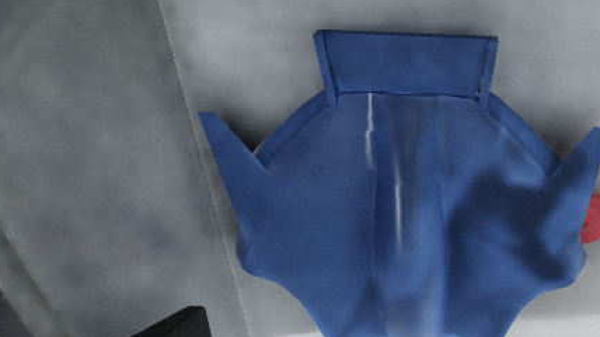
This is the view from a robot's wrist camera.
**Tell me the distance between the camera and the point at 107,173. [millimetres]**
~107mm.

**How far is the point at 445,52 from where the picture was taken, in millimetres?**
~95mm.

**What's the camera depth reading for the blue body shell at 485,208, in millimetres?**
~109mm.

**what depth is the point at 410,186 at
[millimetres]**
~105mm.

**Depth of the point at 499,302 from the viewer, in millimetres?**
~124mm.

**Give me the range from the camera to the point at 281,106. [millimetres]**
~113mm.

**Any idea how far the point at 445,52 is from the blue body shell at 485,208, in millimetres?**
~32mm.

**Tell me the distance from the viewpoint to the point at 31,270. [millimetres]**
~101mm.

